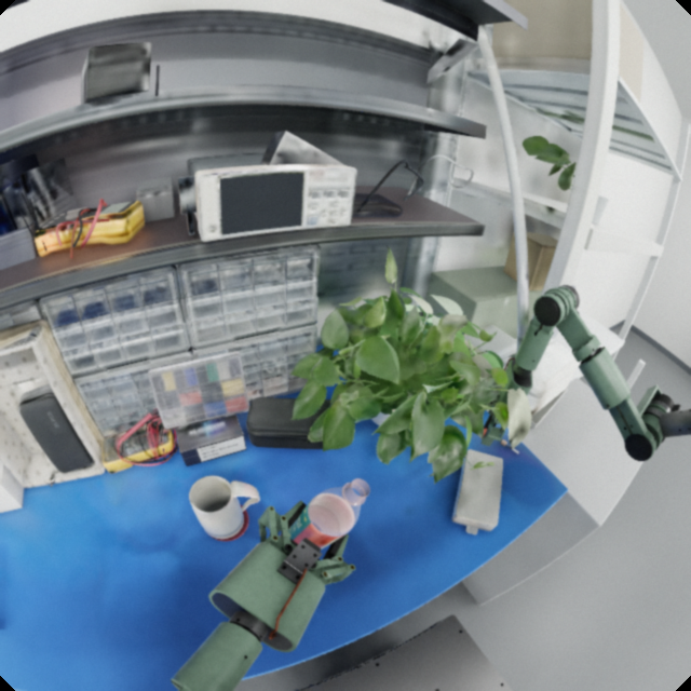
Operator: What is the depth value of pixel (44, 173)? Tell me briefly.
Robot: It's 0.330 metres away.
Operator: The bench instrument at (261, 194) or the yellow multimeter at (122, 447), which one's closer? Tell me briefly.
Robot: I'd say the bench instrument.
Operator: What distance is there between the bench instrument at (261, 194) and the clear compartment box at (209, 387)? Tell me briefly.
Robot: That's roughly 0.418 metres.
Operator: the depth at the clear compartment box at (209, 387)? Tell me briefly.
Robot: Roughly 0.633 metres from the viewpoint.
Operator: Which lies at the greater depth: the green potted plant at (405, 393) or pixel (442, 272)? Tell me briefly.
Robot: It would be pixel (442, 272).
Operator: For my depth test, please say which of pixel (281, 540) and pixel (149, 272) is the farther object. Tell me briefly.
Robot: Farther: pixel (149, 272)
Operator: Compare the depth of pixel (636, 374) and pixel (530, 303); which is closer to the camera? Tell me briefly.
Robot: That's pixel (530, 303).
